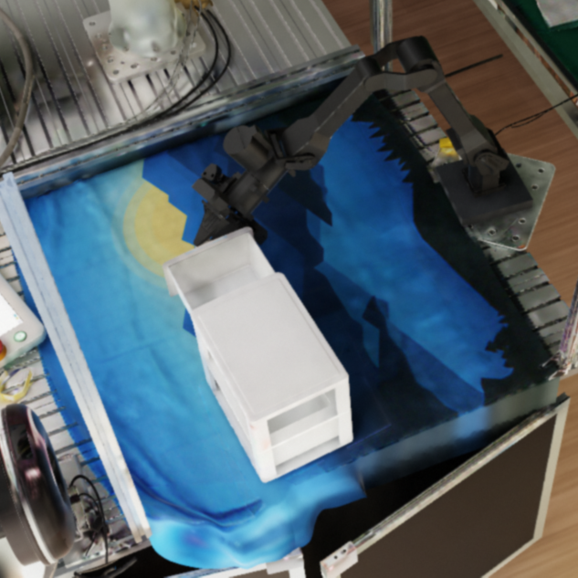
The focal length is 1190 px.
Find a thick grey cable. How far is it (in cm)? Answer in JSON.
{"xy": [21, 114], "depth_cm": 244.2}
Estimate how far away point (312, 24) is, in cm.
254.2
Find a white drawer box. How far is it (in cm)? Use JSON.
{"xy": [226, 290], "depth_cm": 207.6}
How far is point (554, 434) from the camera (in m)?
2.154
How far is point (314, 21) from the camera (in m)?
2.547
